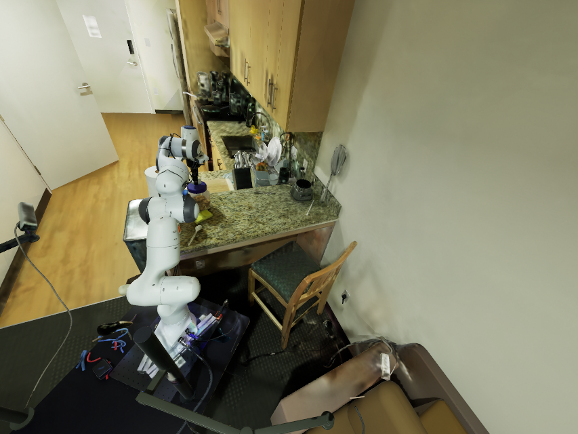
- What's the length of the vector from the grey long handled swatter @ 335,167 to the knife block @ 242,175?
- Somewhere around 2.4 feet.
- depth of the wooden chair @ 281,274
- I'd estimate 5.4 feet.
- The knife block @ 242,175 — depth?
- The depth is 6.0 feet.
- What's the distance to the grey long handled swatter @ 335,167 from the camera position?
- Around 5.3 feet.
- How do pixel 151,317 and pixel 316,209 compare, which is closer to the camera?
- Pixel 151,317 is closer.
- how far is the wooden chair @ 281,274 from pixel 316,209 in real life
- About 1.8 feet apart.
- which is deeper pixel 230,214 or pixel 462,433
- Pixel 230,214 is further away.
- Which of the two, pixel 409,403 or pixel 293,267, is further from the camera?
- Pixel 293,267 is deeper.
